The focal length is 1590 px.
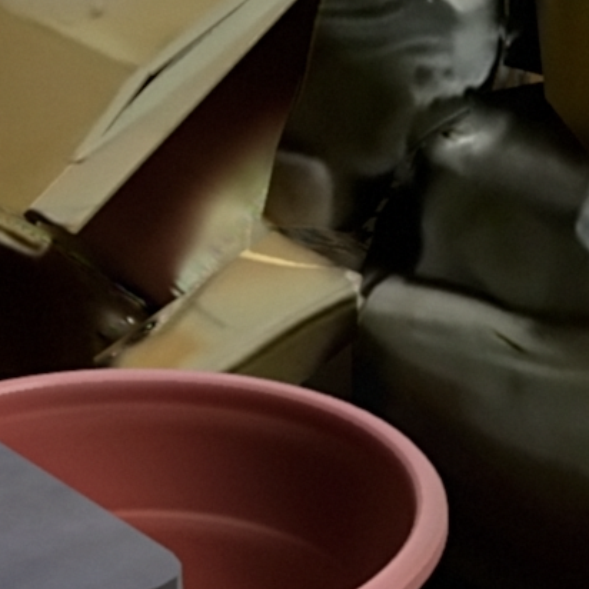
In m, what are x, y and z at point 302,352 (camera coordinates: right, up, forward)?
(0.007, -0.054, 1.470)

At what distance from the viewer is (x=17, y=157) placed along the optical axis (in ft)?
4.327

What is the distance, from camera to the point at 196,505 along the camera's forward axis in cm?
73.9

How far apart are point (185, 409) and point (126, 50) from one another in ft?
2.325

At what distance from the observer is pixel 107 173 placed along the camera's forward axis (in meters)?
1.279

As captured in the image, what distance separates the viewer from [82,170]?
1.287 metres

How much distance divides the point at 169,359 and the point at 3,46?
298 mm

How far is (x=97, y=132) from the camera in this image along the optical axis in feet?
4.342

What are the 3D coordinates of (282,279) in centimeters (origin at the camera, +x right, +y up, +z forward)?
(-1.1, 1.4, 153.4)

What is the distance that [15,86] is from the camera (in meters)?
1.367

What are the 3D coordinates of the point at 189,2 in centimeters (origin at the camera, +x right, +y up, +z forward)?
(-9.3, 26.0, 147.0)

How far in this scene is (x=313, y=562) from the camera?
2.319 feet

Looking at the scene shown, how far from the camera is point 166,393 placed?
735 millimetres

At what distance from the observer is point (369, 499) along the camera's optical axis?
0.674 metres
